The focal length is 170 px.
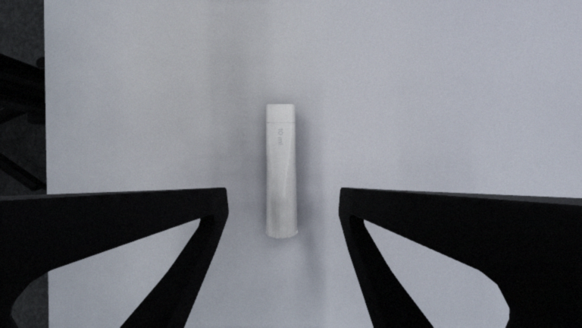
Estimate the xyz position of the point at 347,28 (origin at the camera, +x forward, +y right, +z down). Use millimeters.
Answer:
(130, 43, -104)

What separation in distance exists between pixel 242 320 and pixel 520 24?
0.314 metres

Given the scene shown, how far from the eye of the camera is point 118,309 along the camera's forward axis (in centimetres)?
13.2

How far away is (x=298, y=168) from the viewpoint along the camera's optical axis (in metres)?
0.131

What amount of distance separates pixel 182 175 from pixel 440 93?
0.210 metres

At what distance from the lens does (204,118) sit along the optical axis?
131 mm

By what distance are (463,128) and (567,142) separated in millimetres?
82

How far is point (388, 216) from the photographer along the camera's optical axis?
0.139ft

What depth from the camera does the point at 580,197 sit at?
13.1 cm

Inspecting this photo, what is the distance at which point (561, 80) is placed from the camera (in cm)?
13.1

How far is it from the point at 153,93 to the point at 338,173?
0.511 feet

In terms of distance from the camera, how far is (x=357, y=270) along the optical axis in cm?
6.0

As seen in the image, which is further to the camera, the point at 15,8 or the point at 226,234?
the point at 15,8

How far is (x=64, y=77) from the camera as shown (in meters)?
0.131

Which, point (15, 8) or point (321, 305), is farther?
point (15, 8)

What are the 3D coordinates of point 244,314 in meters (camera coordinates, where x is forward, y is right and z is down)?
(0.132, -0.036, 0.117)
